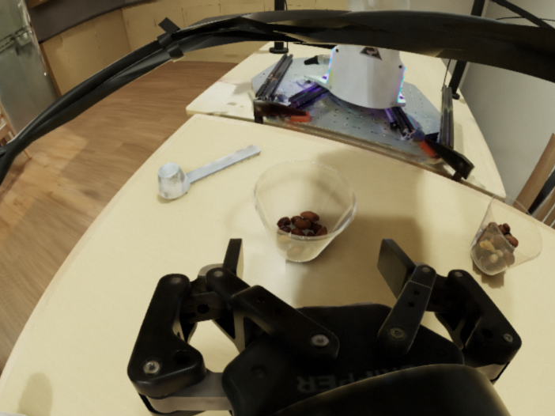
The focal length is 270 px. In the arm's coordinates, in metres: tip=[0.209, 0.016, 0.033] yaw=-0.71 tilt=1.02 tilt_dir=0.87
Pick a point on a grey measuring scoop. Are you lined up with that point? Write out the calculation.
Grey measuring scoop: at (167, 179)
Spot straight below the gripper: (299, 290)
Offset right in the image ~ -0.144 m
Offset up in the image ~ 0.116 m
Image right, in the arm's axes = (cos(yaw), sin(yaw)) = (cos(-0.71), sin(-0.71)) = (0.758, -0.652)
Image up, in the arm's axes = (-sin(yaw), cos(yaw)) = (0.652, 0.758)
Move = offset right * image right + offset up * image up = -0.144 * (0.758, -0.652) + 0.116 * (0.652, 0.758) = (-0.034, 0.182) m
Target = tip + move = (0.209, 0.016) + (-0.034, 0.182) = (0.175, 0.198) m
Distance to move = sqrt((-0.034)**2 + 0.182**2) = 0.185 m
Lined up (within 0.02 m)? 0.185 >= 0.02, so no
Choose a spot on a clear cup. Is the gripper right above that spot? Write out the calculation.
Clear cup: at (278, 191)
Spot straight below the gripper: (299, 290)
Offset right in the image ~ -0.019 m
Offset up in the image ~ 0.085 m
Image right, in the arm's axes = (cos(yaw), sin(yaw)) = (cos(-0.71), sin(-0.71)) = (0.758, -0.652)
Image up, in the arm's axes = (-sin(yaw), cos(yaw)) = (0.652, 0.758)
Move = offset right * image right + offset up * image up = -0.019 * (0.758, -0.652) + 0.085 * (0.652, 0.758) = (0.041, 0.077) m
Target = tip + move = (0.209, 0.016) + (0.041, 0.077) = (0.250, 0.093) m
Distance to move = sqrt(0.041**2 + 0.077**2) = 0.087 m
Lined up (within 0.02 m)? 0.087 >= 0.02, so no
